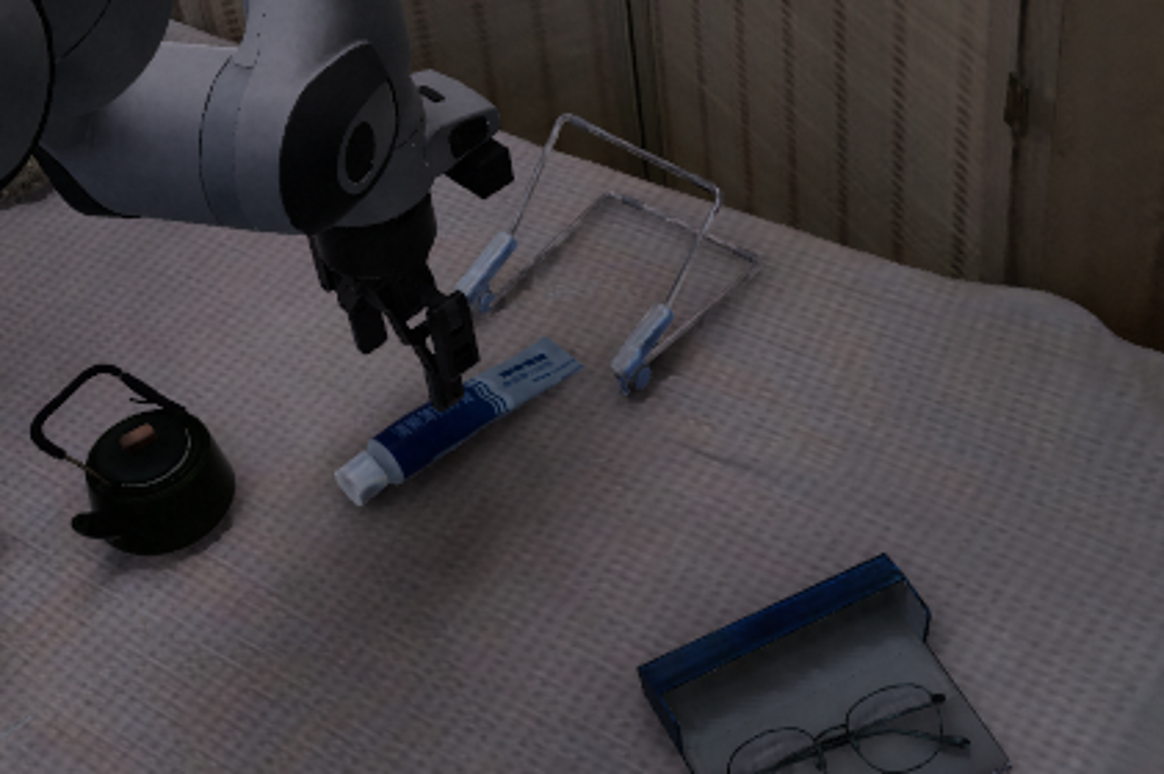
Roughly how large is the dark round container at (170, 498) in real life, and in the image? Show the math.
Physical size ≈ 13.8 cm
Edges: (61, 391), (196, 541)
Size in the image = √((196 - 61)² + (541 - 391)²) = 202 px
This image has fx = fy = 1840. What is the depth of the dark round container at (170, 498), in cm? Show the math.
Distance = focal length × physical size / size in the image = 1840 × 13.8 / 202 = 125.7 cm
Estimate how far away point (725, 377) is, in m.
1.28
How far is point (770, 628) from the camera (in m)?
1.07
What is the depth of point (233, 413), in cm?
131.4
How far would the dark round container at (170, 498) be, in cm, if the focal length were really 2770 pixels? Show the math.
Distance = focal length × physical size / size in the image = 2770 × 13.8 / 202 = 189.2 cm
